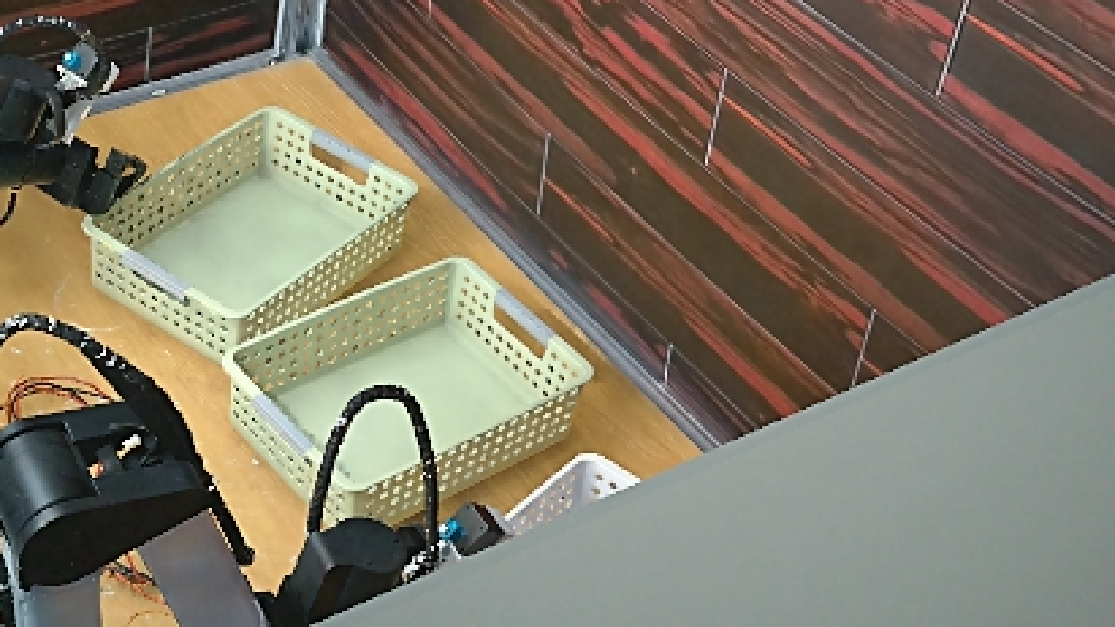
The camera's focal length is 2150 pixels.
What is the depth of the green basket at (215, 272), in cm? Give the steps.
Actual size ≈ 30.3 cm
Opposite edges: (127, 308), (372, 157)
Apparent size = √((372 − 127)² + (308 − 157)²) = 288 px
Depth = focal length × actual size / apparent size = 2150 × 30.3 / 288 = 226.2 cm
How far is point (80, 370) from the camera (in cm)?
204.2
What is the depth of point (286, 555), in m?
1.888
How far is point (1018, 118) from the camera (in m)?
1.670
